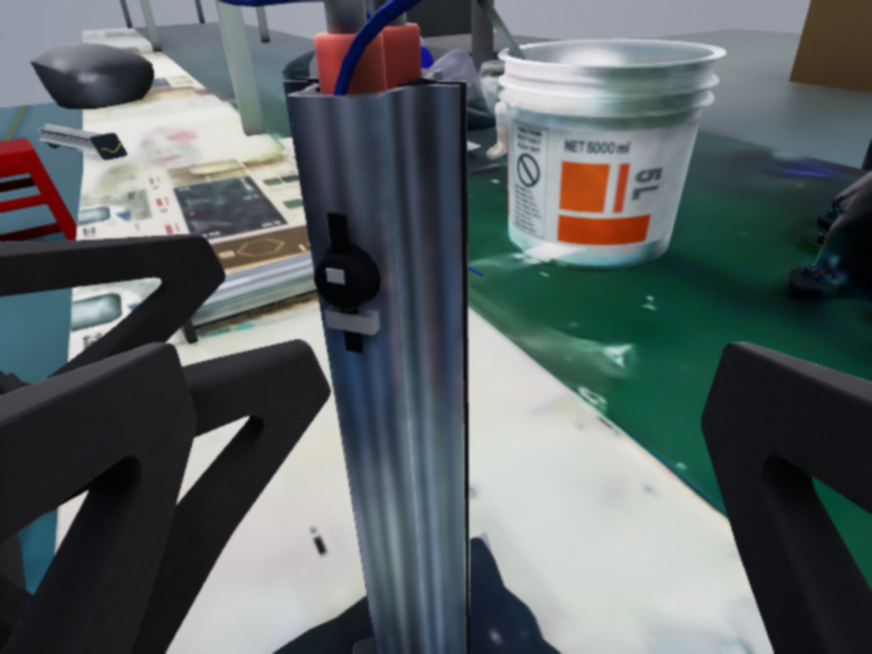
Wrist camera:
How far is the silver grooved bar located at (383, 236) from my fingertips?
About 5.1 centimetres
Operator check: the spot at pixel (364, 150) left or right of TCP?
Left
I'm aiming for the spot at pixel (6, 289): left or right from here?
Left
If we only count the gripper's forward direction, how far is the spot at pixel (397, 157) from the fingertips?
About 5.6 centimetres
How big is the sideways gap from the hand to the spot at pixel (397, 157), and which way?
1.0 centimetres to the left
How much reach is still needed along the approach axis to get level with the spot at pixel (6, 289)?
About 5.3 centimetres
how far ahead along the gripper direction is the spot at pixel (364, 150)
About 5.1 centimetres
